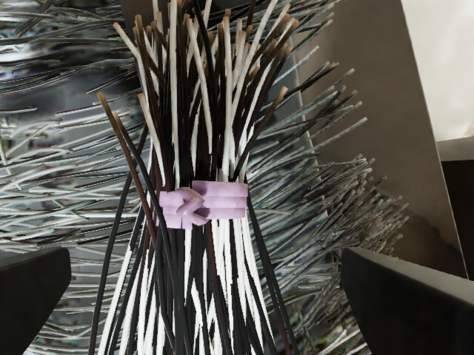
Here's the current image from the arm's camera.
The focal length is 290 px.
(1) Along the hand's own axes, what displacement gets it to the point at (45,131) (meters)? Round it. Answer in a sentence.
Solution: The fingertips will meet the point at (45,131) after a gripper-frame move of 0.08 m left, 0.04 m up and 0.05 m forward.
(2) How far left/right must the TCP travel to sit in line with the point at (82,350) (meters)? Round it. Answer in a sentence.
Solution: The left/right displacement of the point at (82,350) relative to the tool tip is 0.05 m left.
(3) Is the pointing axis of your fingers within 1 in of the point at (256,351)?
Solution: No
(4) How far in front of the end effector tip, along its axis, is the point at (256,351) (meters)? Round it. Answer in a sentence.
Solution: The remaining forward travel before the fingers are even with the point at (256,351) is 0.01 m.
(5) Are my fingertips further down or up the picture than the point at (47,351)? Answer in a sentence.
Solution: The fingertips are further up in the picture.
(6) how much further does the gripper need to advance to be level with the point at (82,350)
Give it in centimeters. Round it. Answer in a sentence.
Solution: Measured along the approach axis, the fingertips are short of the point at (82,350) by 3 cm.
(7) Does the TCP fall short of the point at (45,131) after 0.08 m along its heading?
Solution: No
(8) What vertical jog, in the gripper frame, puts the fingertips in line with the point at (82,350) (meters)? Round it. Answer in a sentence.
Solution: The up/down move of the end effector in its own frame that lines it up with the point at (82,350) is 0.05 m down.
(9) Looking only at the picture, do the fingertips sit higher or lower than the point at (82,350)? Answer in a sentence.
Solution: In the picture, the fingertips appear higher than the point at (82,350).
